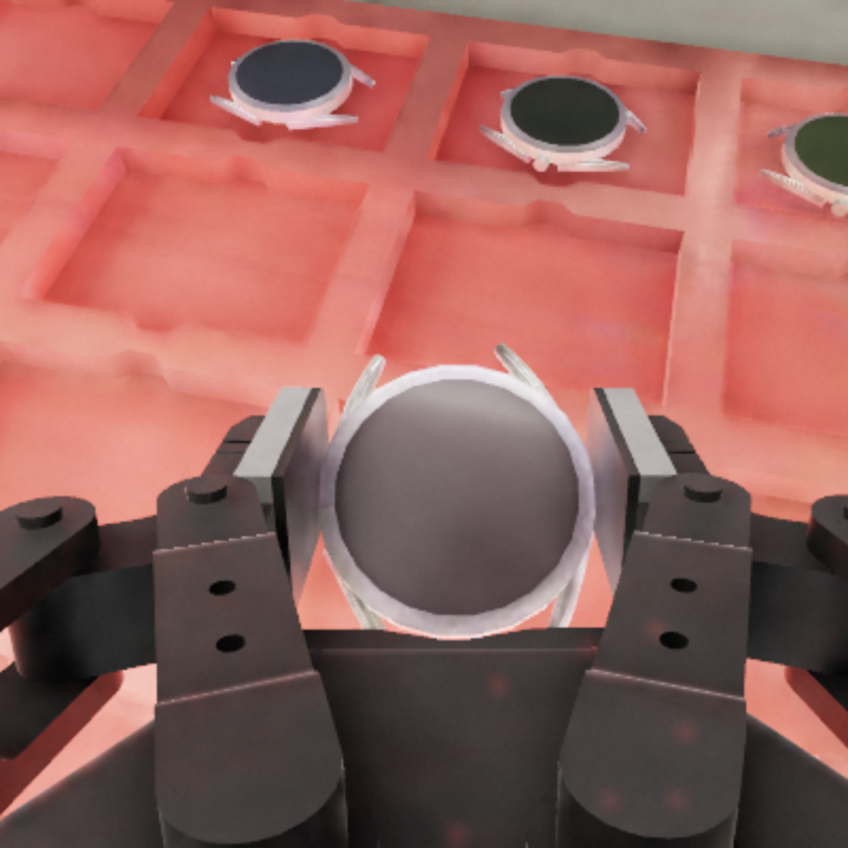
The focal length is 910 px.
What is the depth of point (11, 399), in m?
0.27
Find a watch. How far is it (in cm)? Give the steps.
Location: (488, 467)
Edges: (318, 505), (593, 481)
Apparent size = √((593 - 318)² + (505 - 481)²) = 276 px
True size ≈ 4.5 cm
Distance = focal length · true size / apparent size = 910 · 4.5 / 276 = 14.8 cm
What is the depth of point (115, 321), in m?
0.27
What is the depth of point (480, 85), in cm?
35.9
